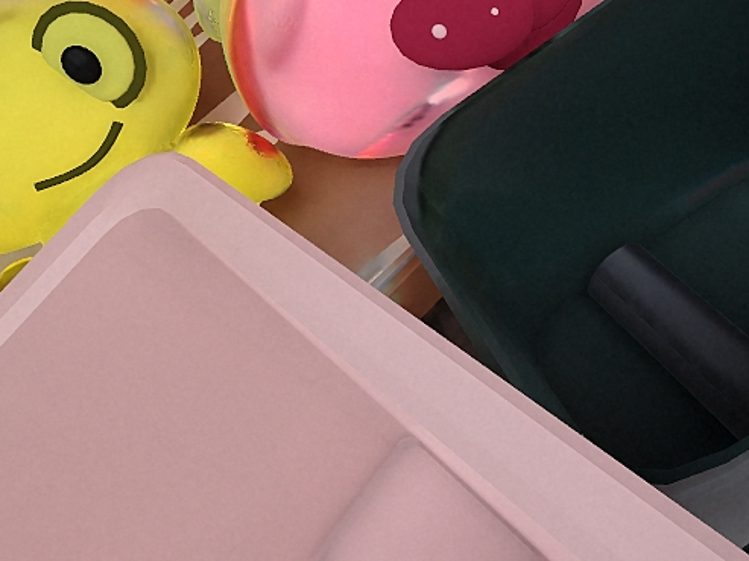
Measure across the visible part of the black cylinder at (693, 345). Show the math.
Physical size ≈ 3.0 cm
Edges: (670, 373), (721, 313)
Size in the image = √((721 - 670)² + (373 - 313)²) = 79 px
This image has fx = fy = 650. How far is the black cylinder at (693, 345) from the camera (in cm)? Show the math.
Depth = focal length × physical size / size in the image = 650 × 3.0 / 79 = 24.7 cm
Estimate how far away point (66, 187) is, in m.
0.261
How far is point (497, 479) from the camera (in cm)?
9.9
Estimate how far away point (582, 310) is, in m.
0.295
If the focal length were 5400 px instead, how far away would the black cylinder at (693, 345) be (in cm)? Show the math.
Depth = focal length × physical size / size in the image = 5400 × 3.0 / 79 = 205.1 cm
